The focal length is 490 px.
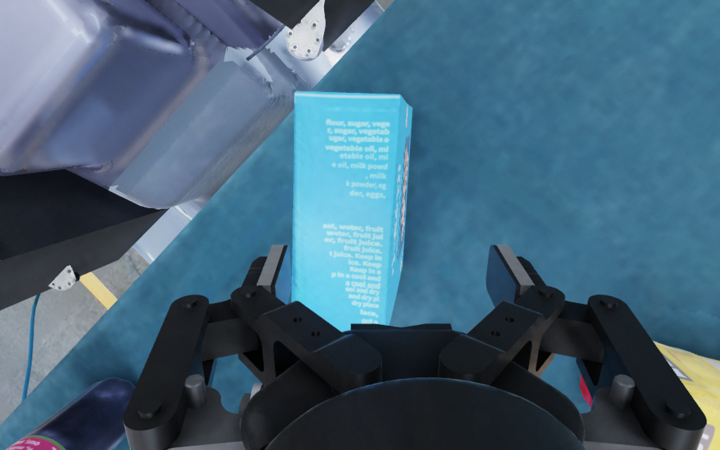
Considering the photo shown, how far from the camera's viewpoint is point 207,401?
12.9 centimetres

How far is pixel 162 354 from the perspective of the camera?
0.444ft

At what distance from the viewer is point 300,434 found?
87mm

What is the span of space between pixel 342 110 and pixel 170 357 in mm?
158

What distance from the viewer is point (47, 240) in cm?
56.2

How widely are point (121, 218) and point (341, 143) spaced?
1.811 ft

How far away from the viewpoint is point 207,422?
0.401 feet

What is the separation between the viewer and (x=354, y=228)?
0.870 ft

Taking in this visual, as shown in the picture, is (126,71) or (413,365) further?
(126,71)

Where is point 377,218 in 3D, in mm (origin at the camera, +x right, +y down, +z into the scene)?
(9, -4, 262)

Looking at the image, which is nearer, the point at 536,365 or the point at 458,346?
the point at 458,346

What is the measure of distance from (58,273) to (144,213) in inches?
5.64

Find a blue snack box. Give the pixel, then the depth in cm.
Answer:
[365, 225], 26.4 cm

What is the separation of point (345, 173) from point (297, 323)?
0.132 meters

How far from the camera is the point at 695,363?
0.384 meters

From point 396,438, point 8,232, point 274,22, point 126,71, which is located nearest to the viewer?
point 396,438

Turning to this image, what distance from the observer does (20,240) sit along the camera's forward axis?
1.751ft

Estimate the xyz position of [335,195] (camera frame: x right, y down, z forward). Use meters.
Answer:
(-0.013, -0.016, 0.263)
